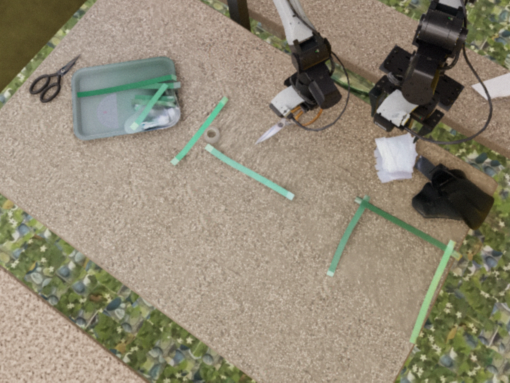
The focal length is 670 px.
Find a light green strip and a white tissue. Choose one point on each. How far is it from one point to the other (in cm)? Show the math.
Light green strip: pixel (239, 166), depth: about 174.9 cm
White tissue: pixel (388, 156), depth: about 174.2 cm
Gap in the image plane: about 38.7 cm
Depth gap = 174.9 - 174.2 = 0.7 cm
Distance = sqrt(gap in the image plane^2 + depth gap^2) = sqrt(38.7^2 + 0.7^2) = 38.7 cm
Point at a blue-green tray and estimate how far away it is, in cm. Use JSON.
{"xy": [86, 115], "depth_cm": 179.7}
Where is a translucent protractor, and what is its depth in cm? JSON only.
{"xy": [105, 107], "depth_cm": 180.2}
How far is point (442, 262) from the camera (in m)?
1.663
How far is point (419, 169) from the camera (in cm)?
173.9
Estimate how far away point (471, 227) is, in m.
1.684
